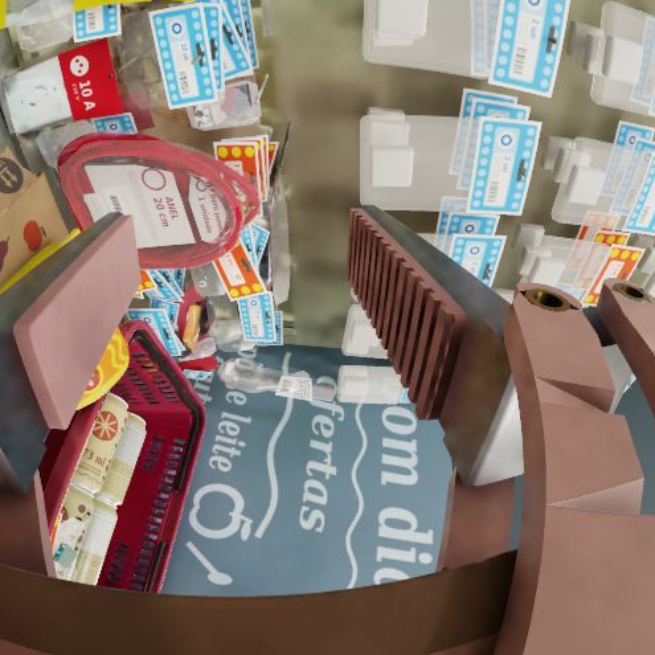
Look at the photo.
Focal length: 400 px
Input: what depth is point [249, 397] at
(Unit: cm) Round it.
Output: 80
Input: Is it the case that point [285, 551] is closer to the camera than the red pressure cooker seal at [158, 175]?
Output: no
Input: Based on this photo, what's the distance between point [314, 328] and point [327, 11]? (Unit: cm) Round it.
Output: 60
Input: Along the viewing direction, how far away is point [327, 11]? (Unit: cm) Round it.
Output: 37
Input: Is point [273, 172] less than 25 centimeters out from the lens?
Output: no
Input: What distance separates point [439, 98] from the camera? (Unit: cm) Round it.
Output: 45
